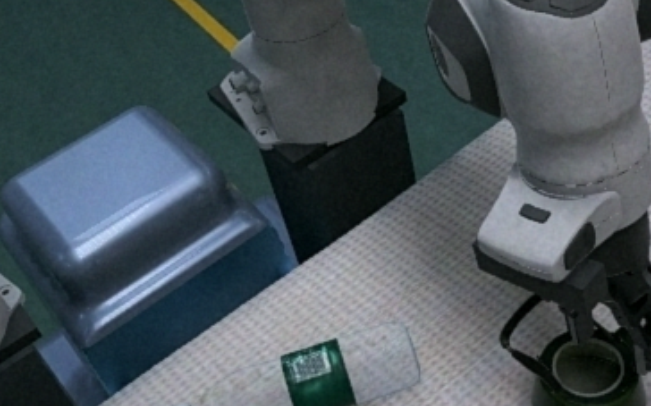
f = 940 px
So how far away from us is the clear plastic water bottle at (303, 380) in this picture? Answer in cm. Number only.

81.8

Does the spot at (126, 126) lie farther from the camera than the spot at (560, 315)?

Yep.

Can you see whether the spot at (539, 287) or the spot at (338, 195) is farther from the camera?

spot at (338, 195)

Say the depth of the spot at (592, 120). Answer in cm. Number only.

54.7

